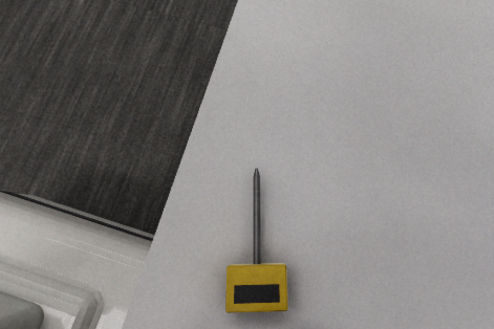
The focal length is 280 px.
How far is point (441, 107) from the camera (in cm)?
17.7
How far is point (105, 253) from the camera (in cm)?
56.4
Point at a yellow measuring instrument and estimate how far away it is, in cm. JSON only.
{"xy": [262, 286], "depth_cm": 13.6}
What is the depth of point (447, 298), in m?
0.152
